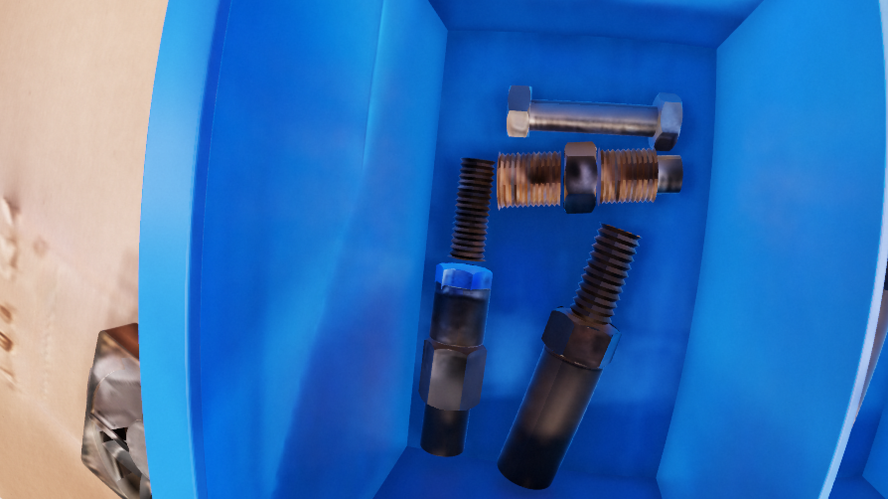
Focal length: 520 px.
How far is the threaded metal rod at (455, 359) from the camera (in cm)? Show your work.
Physical size ≈ 2.3 cm
Opposite edges: (422, 355), (485, 364)
Apparent size = √((485 − 422)² + (364 − 355)²) = 64 px
Depth = focal length × physical size ÷ apparent size = 520 × 2.3 ÷ 64 = 18.7 cm
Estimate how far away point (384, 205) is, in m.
0.14
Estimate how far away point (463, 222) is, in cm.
17.8
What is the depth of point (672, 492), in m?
0.15
